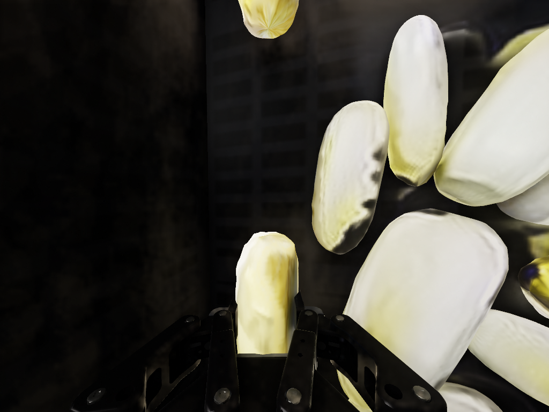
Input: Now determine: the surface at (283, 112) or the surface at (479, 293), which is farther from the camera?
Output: the surface at (283, 112)
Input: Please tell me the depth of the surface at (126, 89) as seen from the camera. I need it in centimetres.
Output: 12.3 centimeters
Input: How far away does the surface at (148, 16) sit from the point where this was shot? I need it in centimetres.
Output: 13.7 centimeters
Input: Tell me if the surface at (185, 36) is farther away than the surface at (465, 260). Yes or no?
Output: yes
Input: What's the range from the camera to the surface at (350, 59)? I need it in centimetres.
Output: 16.3 centimeters
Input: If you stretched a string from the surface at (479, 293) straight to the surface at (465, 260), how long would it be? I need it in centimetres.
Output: 1.7 centimeters
